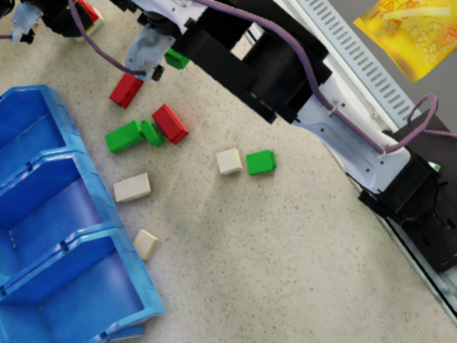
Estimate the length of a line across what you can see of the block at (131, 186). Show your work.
Physical size ≈ 3.5 cm
Edges: (128, 178), (135, 198)
Apparent size = sqrt((135 - 128)^2 + (198 - 178)^2) = 21 px
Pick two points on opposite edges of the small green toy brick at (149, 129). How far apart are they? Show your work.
Physical size ≈ 5.2 cm
Edges: (144, 120), (159, 146)
Apparent size = sqrt((159 - 144)^2 + (146 - 120)^2) = 30 px
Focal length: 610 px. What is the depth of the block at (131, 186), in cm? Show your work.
Depth = focal length * physical size / apparent size = 610 * 3.5 / 21 = 101.7 cm
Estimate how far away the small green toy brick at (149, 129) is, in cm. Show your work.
Depth = focal length * physical size / apparent size = 610 * 5.2 / 30 = 105.7 cm
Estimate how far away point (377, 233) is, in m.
0.863
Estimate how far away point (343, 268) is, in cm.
87.2
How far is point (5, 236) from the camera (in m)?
1.116
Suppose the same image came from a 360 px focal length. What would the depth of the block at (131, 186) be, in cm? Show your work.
Depth = focal length * physical size / apparent size = 360 * 3.5 / 21 = 60.0 cm
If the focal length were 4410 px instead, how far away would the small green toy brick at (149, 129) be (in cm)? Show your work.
Depth = focal length * physical size / apparent size = 4410 * 5.2 / 30 = 764.4 cm
